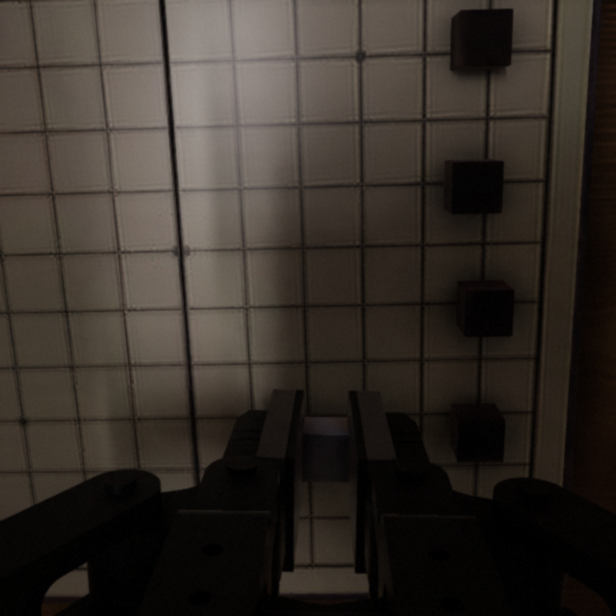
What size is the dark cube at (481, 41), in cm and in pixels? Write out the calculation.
True size ≈ 1.2 cm
Endpoints: (481, 9), (481, 70)
Apparent size = 70 - 9 = 61 px
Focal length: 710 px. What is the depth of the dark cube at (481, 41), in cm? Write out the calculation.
Distance = focal length × true size / apparent size = 710 × 1.2 / 61 = 14.0 cm
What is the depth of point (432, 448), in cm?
17.8
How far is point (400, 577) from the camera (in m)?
0.08
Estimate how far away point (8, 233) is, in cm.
16.7
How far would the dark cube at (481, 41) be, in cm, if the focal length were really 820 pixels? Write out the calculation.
Distance = focal length × true size / apparent size = 820 × 1.2 / 61 = 16.1 cm
